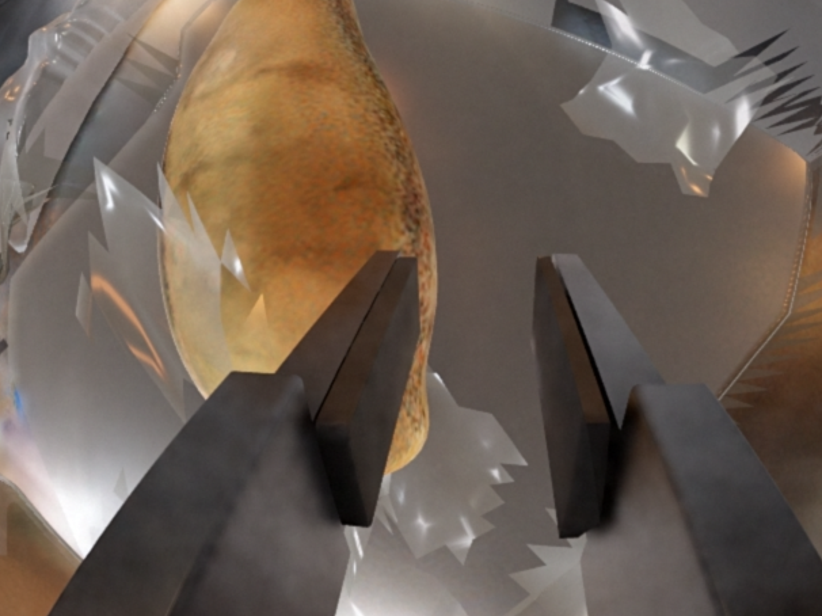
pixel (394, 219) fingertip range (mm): 28
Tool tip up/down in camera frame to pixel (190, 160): up
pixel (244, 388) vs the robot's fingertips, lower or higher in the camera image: lower
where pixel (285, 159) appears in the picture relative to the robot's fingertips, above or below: above
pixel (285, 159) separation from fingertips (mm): 50
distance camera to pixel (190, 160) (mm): 85
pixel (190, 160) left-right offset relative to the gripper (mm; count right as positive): -66
